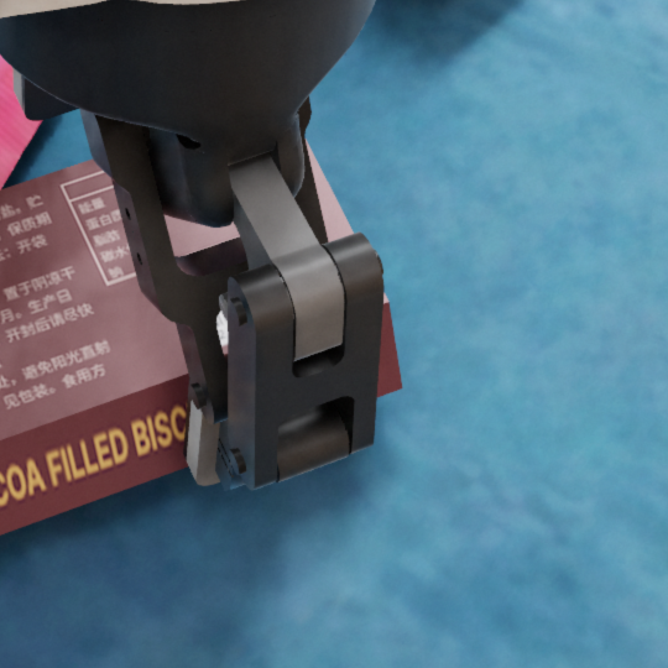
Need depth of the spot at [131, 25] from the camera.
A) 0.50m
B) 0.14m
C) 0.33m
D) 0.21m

A) 0.50m

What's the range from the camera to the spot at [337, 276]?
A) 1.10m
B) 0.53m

B) 0.53m

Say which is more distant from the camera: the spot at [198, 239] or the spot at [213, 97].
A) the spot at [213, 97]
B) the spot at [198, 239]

B) the spot at [198, 239]

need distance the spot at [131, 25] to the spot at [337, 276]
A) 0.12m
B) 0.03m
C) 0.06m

C) 0.06m

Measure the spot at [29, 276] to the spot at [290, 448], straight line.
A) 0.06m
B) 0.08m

B) 0.08m

